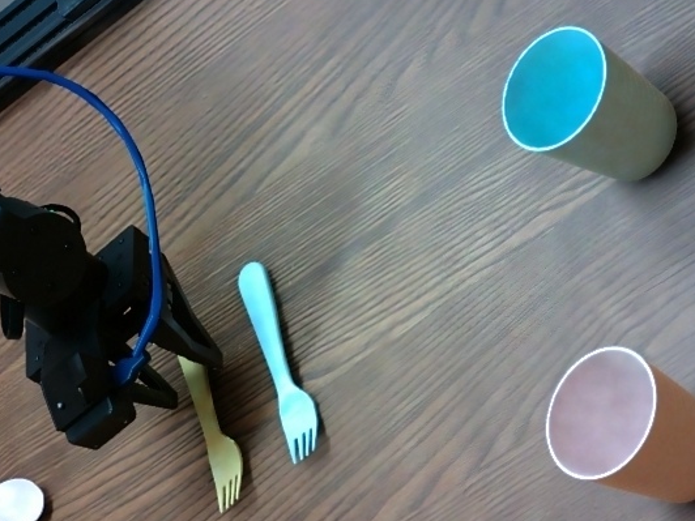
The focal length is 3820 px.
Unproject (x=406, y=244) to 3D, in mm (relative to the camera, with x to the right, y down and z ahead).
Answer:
(37, -10, 2352)

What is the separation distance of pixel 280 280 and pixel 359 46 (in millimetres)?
159

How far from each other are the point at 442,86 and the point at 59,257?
0.915ft

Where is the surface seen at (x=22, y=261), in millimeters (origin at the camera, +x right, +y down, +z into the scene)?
(-191, 1, 2250)

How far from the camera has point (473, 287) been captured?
2.30 meters

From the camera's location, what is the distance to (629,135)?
7.189 feet

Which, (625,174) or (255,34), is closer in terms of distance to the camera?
(625,174)

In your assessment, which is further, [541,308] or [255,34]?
[255,34]

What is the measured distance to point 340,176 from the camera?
7.917ft

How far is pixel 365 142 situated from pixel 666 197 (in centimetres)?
25.9

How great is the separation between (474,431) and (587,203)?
151 mm

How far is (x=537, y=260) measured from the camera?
227.3cm

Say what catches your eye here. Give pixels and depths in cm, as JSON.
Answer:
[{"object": "white spoon", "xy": [25, 504], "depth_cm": 251.0}, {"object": "pink cup", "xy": [674, 461], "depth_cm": 208.2}, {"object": "yellow fork", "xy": [227, 456], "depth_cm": 239.2}]

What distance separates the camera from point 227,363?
2426mm

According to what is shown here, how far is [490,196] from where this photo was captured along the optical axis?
2.32 m

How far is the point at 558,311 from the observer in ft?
7.38

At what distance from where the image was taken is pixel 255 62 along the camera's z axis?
2.50 metres
